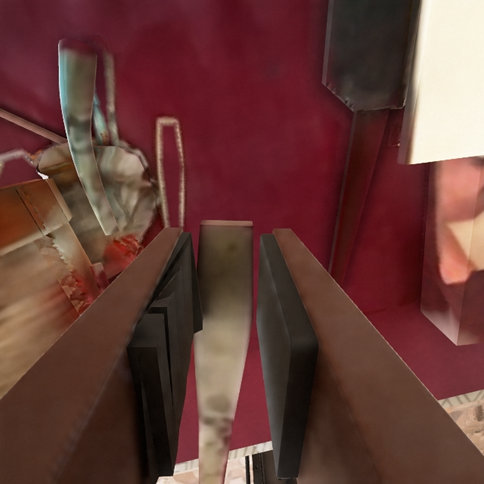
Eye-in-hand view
How far away along the pointing direction is the thin wooden stick from the gripper fingertips? Roughly is fine.

About 12 cm

How far does the thin wooden stick sit to either side of the jaws? Roughly is fine.

12 cm to the left

Seen from my wrist camera, is the thin wooden stick above or below my line, and how far? Roughly is fine.

4 cm up

